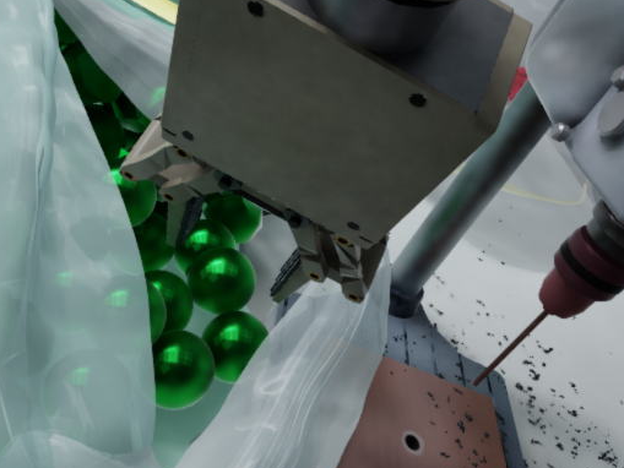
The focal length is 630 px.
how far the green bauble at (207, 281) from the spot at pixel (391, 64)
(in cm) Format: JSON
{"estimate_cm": 21.6}
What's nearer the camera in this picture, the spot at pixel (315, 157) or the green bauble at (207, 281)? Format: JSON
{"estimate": "spot at pixel (315, 157)"}
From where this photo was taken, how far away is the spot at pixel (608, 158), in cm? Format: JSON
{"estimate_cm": 22.2}
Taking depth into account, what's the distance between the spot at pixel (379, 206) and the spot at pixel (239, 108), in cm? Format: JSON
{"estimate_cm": 5.1}
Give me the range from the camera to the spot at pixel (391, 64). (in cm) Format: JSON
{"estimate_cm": 14.3}
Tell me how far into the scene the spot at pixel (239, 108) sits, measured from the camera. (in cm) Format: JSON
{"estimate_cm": 17.7}
